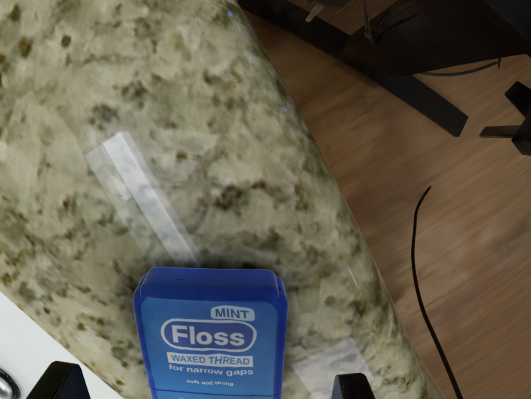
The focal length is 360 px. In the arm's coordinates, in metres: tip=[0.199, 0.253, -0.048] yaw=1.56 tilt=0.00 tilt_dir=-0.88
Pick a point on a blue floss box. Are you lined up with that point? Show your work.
Blue floss box: at (220, 364)
Going straight down, the gripper lands at: (209, 370)
Offset right in the picture: about 0.003 m
Offset up in the picture: about 0.003 m
Picture right, in the arm's axes = (cos(yaw), sin(yaw)) = (cos(1.56), sin(1.56)) = (0.011, 1.000)
Picture up, in the arm's axes = (-sin(yaw), cos(yaw)) = (-1.000, 0.011)
Move = offset right * picture right + offset up * picture up = 0.003 * (0.011, 1.000) + 0.003 * (-1.000, 0.011) = (-0.003, 0.003) m
Target = tip + move = (0.199, 0.253) + (-0.003, 0.003) = (0.196, 0.256) m
Distance to move = sqrt((-0.003)^2 + 0.003^2) = 0.004 m
Lined up (within 0.02 m)? 0.004 < 0.02, so yes
